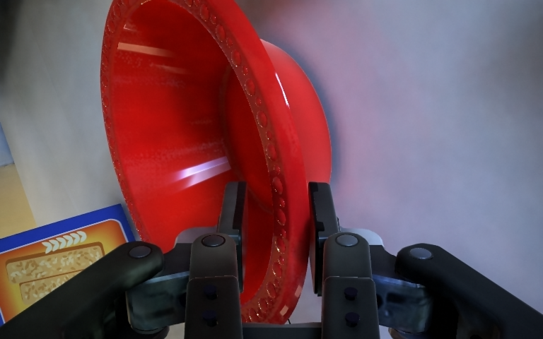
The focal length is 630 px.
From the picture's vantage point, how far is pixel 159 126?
0.30 m

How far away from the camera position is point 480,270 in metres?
0.20

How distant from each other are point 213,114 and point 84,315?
0.566 ft

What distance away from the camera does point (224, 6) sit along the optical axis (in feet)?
0.64

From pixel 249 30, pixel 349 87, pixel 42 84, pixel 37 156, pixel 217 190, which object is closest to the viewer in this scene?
pixel 249 30

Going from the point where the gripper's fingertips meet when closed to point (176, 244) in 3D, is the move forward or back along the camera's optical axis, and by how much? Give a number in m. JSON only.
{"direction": "back", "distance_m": 0.038}

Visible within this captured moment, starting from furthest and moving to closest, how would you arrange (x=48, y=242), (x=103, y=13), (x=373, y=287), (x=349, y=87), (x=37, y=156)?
(x=37, y=156) > (x=48, y=242) > (x=103, y=13) > (x=349, y=87) > (x=373, y=287)

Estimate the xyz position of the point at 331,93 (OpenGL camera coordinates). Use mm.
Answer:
(23, 29, -237)

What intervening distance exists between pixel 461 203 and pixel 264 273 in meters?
0.09

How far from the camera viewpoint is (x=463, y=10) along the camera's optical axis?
0.593ft

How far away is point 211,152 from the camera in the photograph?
12.00 inches

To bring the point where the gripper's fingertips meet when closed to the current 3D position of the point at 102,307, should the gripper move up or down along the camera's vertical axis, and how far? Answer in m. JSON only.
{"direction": "down", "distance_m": 0.020}

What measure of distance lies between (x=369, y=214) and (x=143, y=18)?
119 mm

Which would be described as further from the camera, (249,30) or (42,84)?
(42,84)

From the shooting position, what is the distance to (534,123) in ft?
0.56

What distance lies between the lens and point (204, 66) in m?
0.28

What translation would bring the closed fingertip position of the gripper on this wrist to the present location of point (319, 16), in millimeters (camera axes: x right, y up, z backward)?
(16, 69, -19)

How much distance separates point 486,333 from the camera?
0.14 metres

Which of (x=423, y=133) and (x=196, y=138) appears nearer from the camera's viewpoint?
(x=423, y=133)

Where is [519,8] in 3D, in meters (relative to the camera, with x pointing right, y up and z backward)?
(0.066, 0.043, -0.167)

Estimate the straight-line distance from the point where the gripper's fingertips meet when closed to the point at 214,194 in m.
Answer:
0.09

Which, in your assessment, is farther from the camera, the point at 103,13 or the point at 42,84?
the point at 42,84

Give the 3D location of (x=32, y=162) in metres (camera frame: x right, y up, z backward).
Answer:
(-0.245, 0.007, -0.642)

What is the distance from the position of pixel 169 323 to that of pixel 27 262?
0.28 meters

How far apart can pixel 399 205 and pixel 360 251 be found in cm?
6.6

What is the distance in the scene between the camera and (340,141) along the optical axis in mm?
240
